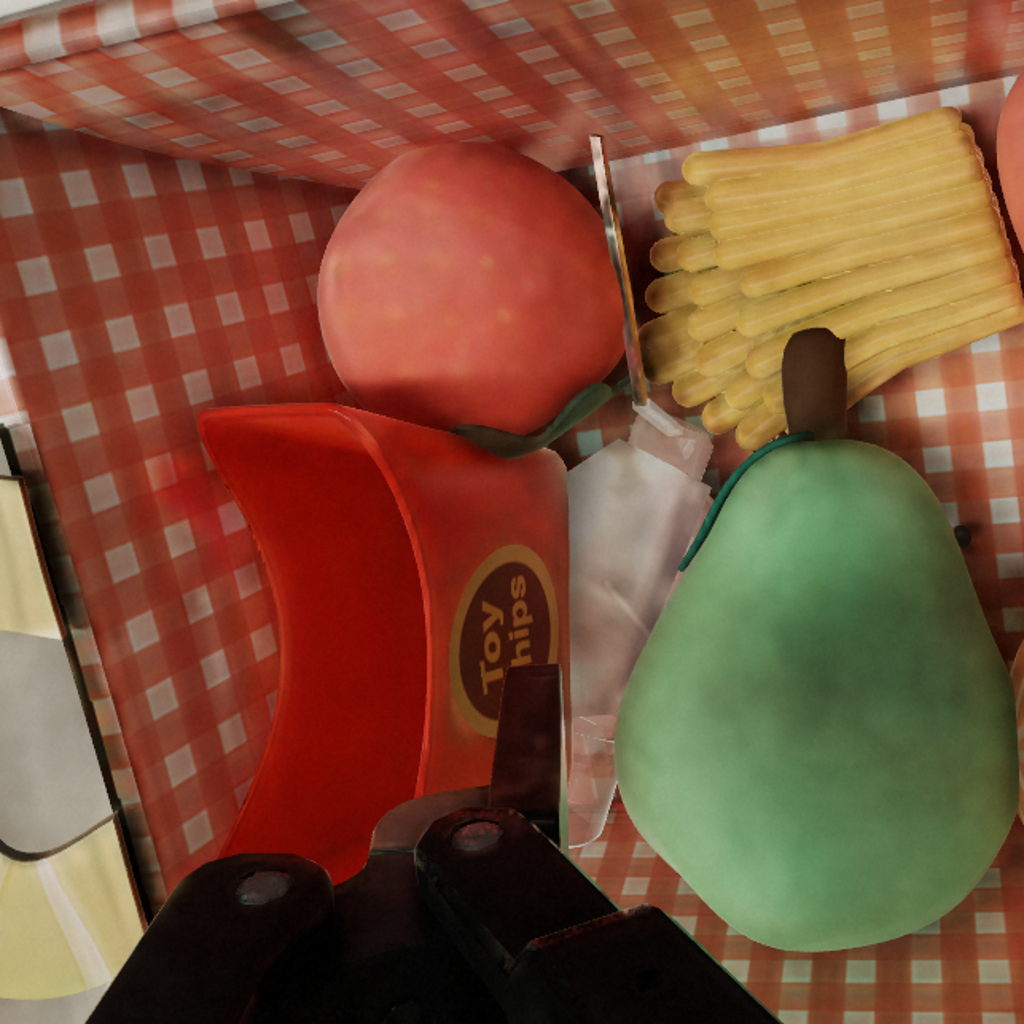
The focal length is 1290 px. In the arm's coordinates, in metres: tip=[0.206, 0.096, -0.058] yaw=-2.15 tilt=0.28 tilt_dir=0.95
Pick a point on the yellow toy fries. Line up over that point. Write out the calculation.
Yellow toy fries: at (867, 231)
Where the gripper would land: (829, 610)
Gap right in the picture ≈ 0.004 m
Gap up in the picture ≈ 0.055 m
Picture right, in the arm's axes = (cos(yaw), sin(yaw)) = (cos(-2.15), sin(-2.15)) = (-0.547, -0.837)
Picture up, in the arm's axes = (-sin(yaw), cos(yaw)) = (0.837, -0.547)
Move = gap right · picture right + gap up · picture up = 0.004 · (-0.547, -0.837) + 0.055 · (0.837, -0.547) = (0.044, -0.033) m
New position = tip + move = (0.206, 0.096) + (0.044, -0.033) = (0.250, 0.063) m
Distance to move = √(0.044² + (-0.033)²) = 0.055 m
Lined up to begin with (within 0.02 m)? 0.055 ≥ 0.02, so no
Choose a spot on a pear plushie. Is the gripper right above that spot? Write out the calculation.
Pear plushie: at (797, 782)
Where the gripper would land: (829, 610)
Gap right in the picture ≈ -0.003 m
Gap up in the picture ≈ -0.020 m
Picture right, in the arm's axes = (cos(yaw), sin(yaw)) = (cos(-2.15), sin(-2.15)) = (-0.547, -0.837)
Picture up, in the arm's axes = (-sin(yaw), cos(yaw)) = (0.837, -0.547)
Move = gap right · picture right + gap up · picture up = -0.003 · (-0.547, -0.837) + (-0.020) · (0.837, -0.547) = (-0.015, 0.013) m
New position = tip + move = (0.206, 0.096) + (-0.015, 0.013) = (0.191, 0.109) m
Distance to move = √((-0.015)² + 0.013²) = 0.01985 m
Lined up (within 0.02 m)? 0.01985 < 0.02, so yes
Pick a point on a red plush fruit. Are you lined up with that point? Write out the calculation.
Red plush fruit: at (484, 293)
Where the gripper would land: (829, 610)
Gap right in the picture ≈ -0.051 m
Gap up in the picture ≈ 0.050 m
Picture right, in the arm's axes = (cos(yaw), sin(yaw)) = (cos(-2.15), sin(-2.15)) = (-0.547, -0.837)
Picture up, in the arm's axes = (-sin(yaw), cos(yaw)) = (0.837, -0.547)
Move = gap right · picture right + gap up · picture up = -0.051 · (-0.547, -0.837) + 0.050 · (0.837, -0.547) = (0.070, 0.015) m
New position = tip + move = (0.206, 0.096) + (0.070, 0.015) = (0.276, 0.111) m
Distance to move = √(0.070² + 0.015²) = 0.072 m
Lined up (within 0.02 m)? 0.072 ≥ 0.02, so no
